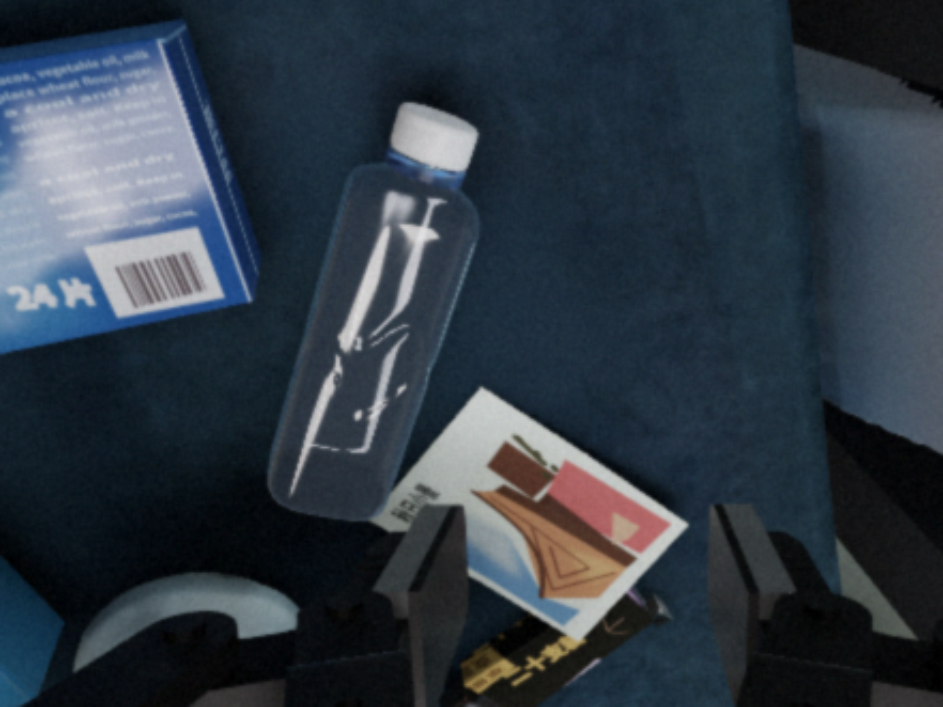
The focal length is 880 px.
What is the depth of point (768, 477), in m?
0.512
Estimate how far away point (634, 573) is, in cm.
49.6
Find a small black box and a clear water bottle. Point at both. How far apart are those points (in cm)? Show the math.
Small black box: pixel (518, 676), depth ≈ 51.4 cm
Clear water bottle: pixel (400, 201), depth ≈ 33.3 cm
Offset across the image ≈ 24.2 cm
Depth offset = 51.4 - 33.3 = 18.1 cm
Distance = √(offset across the image² + depth offset²) = √(24.2² + 18.1²) = 30.2 cm
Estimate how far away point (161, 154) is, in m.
0.308
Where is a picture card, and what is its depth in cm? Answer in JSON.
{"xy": [557, 554], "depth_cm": 48.5}
